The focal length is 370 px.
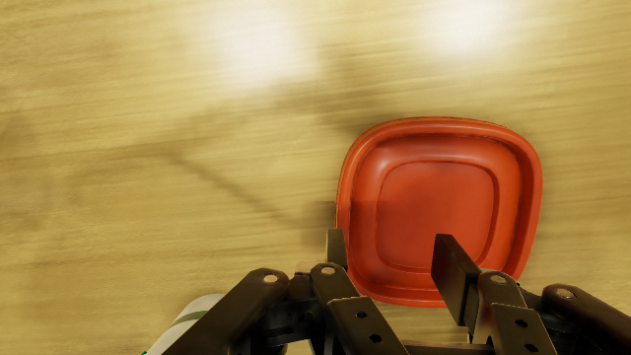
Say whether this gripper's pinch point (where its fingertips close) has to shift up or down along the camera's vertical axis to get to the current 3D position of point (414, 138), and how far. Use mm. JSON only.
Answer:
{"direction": "up", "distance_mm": 53}

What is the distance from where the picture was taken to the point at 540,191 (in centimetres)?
20.1

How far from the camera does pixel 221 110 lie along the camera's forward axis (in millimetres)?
207

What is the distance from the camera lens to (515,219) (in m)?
0.214

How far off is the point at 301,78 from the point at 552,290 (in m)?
0.148

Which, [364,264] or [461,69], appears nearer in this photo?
[461,69]

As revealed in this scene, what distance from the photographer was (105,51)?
200mm

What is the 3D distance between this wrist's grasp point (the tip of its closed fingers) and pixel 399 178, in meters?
0.052

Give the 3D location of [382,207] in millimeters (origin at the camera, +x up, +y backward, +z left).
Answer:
(-17, -214, -38)

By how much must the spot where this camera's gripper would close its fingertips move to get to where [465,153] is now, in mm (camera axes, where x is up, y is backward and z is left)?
(45, -32, -49)

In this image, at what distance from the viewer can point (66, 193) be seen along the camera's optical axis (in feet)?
0.731

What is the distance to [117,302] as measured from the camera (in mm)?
243

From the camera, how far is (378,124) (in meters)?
0.204

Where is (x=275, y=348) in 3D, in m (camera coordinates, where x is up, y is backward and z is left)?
(-0.054, -0.117, 0.013)

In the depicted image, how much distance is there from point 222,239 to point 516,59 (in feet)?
0.637

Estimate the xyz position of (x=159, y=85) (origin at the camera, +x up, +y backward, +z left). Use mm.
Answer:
(51, -204, 86)

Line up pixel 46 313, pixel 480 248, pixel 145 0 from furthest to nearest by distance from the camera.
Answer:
pixel 46 313 → pixel 480 248 → pixel 145 0

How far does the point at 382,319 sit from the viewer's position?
90 mm

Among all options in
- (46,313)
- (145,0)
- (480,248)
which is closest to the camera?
(145,0)

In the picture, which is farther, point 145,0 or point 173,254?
point 173,254

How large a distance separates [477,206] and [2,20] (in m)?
0.278

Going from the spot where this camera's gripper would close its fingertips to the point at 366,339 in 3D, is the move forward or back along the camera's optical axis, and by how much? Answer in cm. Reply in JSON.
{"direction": "back", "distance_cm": 8.6}

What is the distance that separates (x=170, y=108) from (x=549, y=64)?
206 millimetres

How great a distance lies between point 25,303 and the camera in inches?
9.63

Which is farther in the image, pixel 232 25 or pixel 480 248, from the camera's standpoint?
pixel 480 248

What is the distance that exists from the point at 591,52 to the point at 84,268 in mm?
319

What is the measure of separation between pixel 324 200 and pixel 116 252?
0.135 meters
